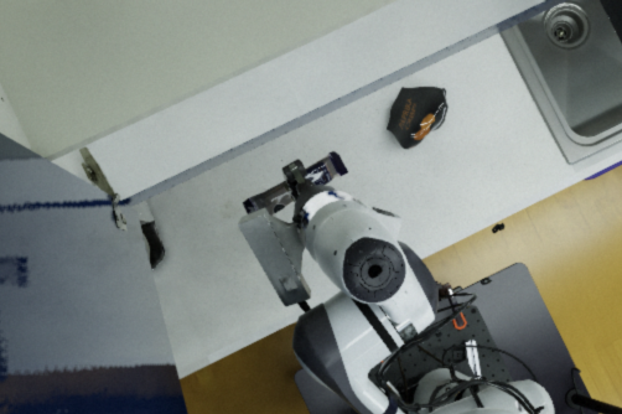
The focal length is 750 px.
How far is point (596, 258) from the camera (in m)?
2.641
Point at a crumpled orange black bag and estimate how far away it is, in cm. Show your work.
Location: (415, 110)
Opposite edges: (410, 148), (424, 86)
Apparent size = √((424 − 410)² + (148 − 86)²) = 64 px
True size ≈ 15.0 cm
Distance = focal length × true size ÷ apparent size = 750 × 15.0 ÷ 64 = 175.8 cm
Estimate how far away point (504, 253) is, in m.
2.624
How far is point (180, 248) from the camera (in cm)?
170.4
